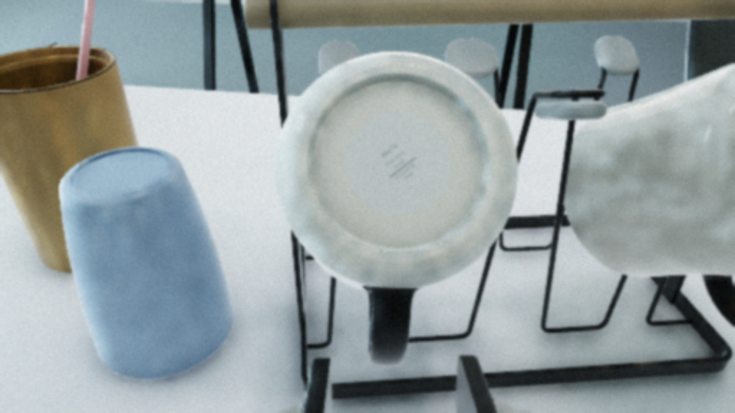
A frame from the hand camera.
1. Depth of the blue cup near (106, 211) from the viewer?
A) 9.2 inches
B) 3.4 inches
C) 5.6 inches
D) 15.2 inches
A)
2. I need the actual distance from the pink stick near (91, 9) to the spot at (201, 125), not the on-screen one.
A) 4.8 inches
B) 15.0 inches
C) 26.4 inches
D) 8.5 inches
D)
3. Give me the range from the camera to the pink stick near (91, 9).
A) 21.6 inches
B) 35.1 inches
C) 13.3 inches
D) 8.2 inches
C)
4. How far is the blue cup near (106, 211) from the spot at (445, 152)?
A) 11.8 inches
B) 3.0 inches
C) 6.0 inches
C)
5. Need depth of the white mug near (394, 214) from the camera.
A) 14.5 inches
B) 3.5 inches
C) 7.2 inches
C)
6. Need depth of the spot at (633, 400) from the camera.
A) 22.9 inches
B) 10.8 inches
B)
